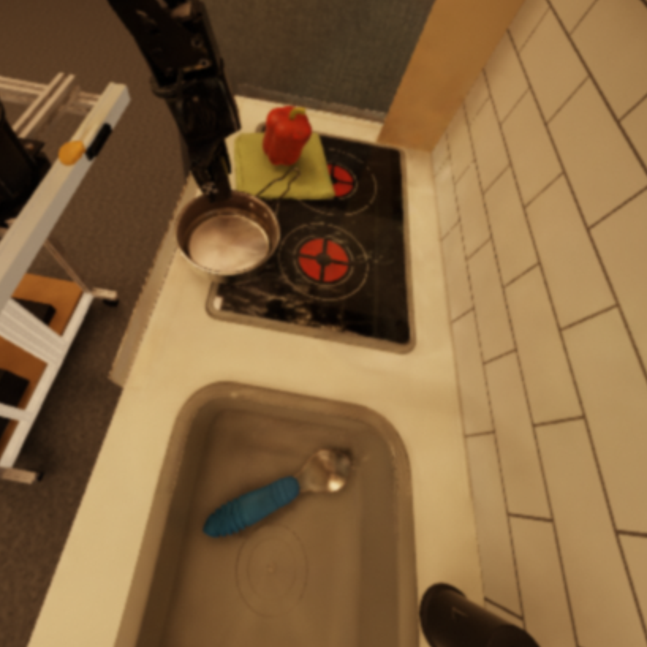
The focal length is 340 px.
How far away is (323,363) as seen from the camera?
0.311 m

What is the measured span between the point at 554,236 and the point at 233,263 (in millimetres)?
249

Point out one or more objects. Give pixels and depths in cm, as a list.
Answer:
- blue-handled spoon (321, 476): 34.1 cm
- silver pot (238, 223): 33.5 cm
- red pepper (285, 124): 32.2 cm

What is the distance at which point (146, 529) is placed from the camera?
237 millimetres

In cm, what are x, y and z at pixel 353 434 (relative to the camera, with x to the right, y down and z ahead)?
(2.1, 9.4, 34.4)

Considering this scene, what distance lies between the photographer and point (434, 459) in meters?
0.306

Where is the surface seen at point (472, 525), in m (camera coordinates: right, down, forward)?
(0.100, 0.138, 0.296)

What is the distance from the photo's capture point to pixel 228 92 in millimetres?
215

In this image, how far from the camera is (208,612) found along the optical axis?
290 mm

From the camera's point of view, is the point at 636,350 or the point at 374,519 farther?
the point at 374,519

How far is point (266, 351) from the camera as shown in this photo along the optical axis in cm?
30.2

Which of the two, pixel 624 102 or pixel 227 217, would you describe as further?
pixel 227 217

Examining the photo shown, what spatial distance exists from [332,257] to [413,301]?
0.292 feet

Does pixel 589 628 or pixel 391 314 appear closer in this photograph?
pixel 589 628

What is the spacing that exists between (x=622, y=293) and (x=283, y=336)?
0.219 metres

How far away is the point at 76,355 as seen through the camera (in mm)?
867

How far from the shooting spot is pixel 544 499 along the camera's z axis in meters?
0.240

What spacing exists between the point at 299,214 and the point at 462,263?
0.169 metres
